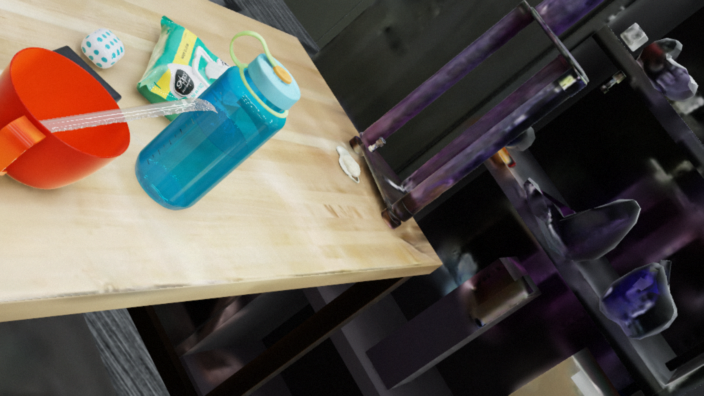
(1) Estimate the real-world distance between the long clear plastic strip near (x=108, y=115) and the blue water bottle near (x=189, y=153).
Solution: 0.11 m
(2) which one closer to camera, the spot at pixel (x=334, y=214) or the blue water bottle near (x=189, y=153)?
Solution: The blue water bottle near (x=189, y=153)
(3) How far is the stand near (x=529, y=104) from me, looking through this camera?
Solution: 1.42 m
(4) Give me the range from the camera to the spot at pixel (x=356, y=193).
Solution: 1.51 m
(5) Can you estimate how far the spot at pixel (x=334, y=214) is from the stand near (x=529, y=104)?
Solution: 0.39 m
